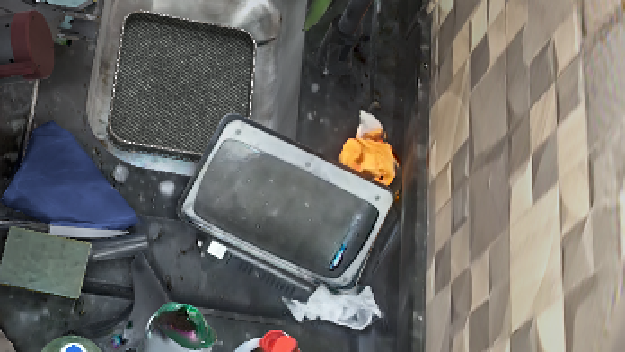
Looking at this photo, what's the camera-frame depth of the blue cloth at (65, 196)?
149 cm or so.

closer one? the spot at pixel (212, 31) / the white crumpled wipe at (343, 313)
Going with the white crumpled wipe at (343, 313).

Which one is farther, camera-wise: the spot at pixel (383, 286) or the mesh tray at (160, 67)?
Farther: the mesh tray at (160, 67)

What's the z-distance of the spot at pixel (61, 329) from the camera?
I'd say 143 cm.

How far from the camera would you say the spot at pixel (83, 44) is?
Close to 164 cm.

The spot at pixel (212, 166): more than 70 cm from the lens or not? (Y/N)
Y.

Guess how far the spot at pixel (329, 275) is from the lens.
153 cm or so.

